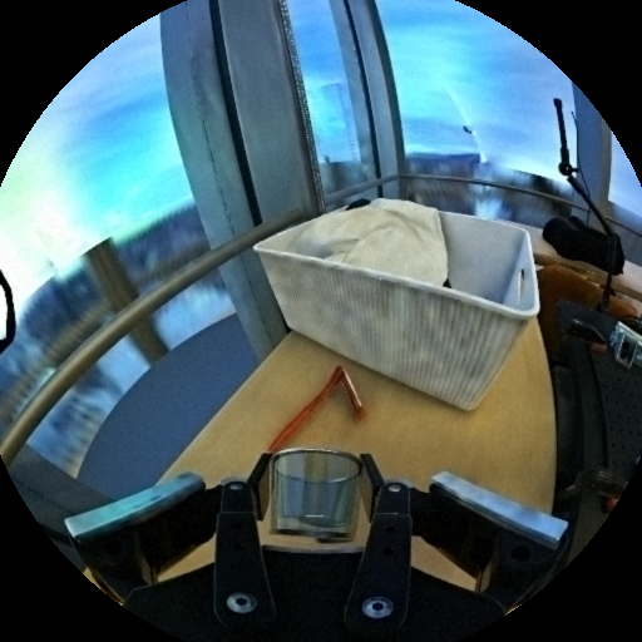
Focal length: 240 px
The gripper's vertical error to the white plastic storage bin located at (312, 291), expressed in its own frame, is 5.7 in up.
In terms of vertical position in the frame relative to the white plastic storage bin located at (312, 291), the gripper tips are further down.
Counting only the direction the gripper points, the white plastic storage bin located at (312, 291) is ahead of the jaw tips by 7.1 in.
